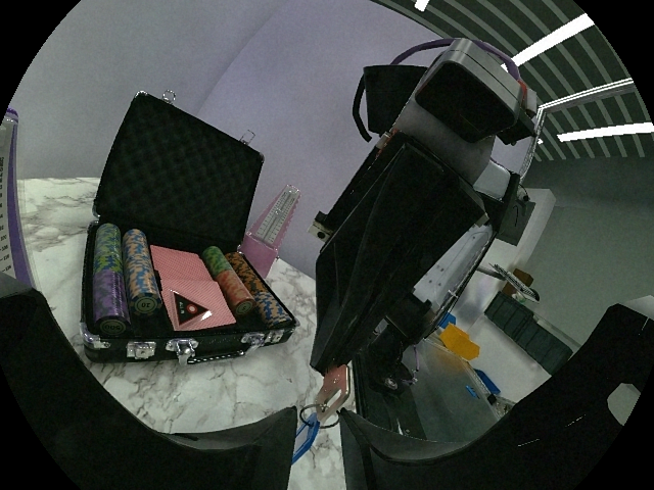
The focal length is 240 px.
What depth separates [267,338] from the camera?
298 millimetres

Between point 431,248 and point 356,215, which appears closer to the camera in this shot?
point 431,248

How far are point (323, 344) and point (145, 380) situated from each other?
0.19 metres

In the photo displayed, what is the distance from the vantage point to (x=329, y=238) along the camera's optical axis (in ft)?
0.52

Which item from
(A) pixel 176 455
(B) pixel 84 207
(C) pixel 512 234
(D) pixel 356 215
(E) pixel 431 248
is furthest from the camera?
(C) pixel 512 234

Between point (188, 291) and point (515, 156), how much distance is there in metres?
0.96

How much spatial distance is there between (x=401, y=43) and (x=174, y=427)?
998 millimetres

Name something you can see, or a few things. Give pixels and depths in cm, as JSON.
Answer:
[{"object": "playing card", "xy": [197, 267], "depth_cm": 33.5}, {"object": "black poker case", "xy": [186, 164], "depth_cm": 34.1}]

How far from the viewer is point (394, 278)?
114mm

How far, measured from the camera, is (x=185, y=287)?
10.85 inches

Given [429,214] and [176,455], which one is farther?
[429,214]

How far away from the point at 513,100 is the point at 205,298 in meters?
0.35

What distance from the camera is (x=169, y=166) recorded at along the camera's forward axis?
317 millimetres

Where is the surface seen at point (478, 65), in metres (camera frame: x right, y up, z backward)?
(0.061, 0.073, -0.064)

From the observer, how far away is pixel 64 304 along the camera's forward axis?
137 mm

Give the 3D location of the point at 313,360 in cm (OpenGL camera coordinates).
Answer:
(-0.7, -6.1, -11.6)

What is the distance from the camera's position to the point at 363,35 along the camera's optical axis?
56.5 centimetres

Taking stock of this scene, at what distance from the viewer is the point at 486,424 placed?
0.38 metres
